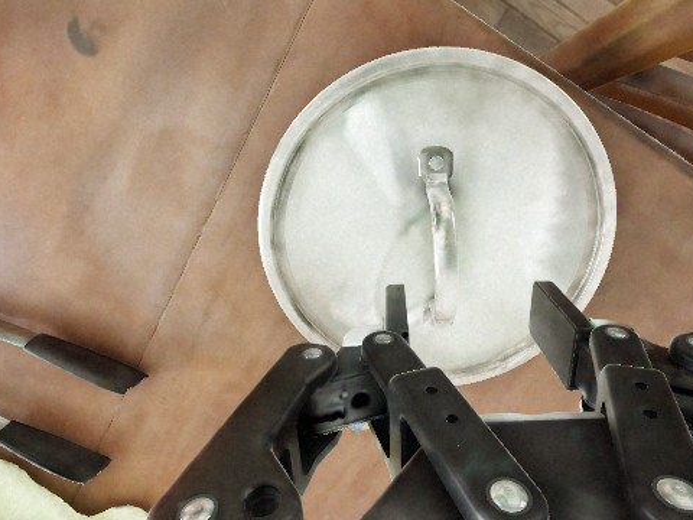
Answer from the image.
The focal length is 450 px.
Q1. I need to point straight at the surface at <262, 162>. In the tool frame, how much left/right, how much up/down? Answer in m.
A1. 0.101 metres left, then 0.034 metres up

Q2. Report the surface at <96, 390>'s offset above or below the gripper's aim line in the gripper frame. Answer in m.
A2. 0.126 metres down

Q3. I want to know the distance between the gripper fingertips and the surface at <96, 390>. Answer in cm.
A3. around 29.2 centimetres

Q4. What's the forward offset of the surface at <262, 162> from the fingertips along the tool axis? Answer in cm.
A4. around 12.2 centimetres

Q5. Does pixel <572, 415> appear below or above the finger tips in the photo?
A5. below

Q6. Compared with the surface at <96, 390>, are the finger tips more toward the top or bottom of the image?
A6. top

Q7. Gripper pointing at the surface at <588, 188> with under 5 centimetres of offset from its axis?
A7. no

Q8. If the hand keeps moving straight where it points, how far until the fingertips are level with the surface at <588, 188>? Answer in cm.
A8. around 8.0 centimetres

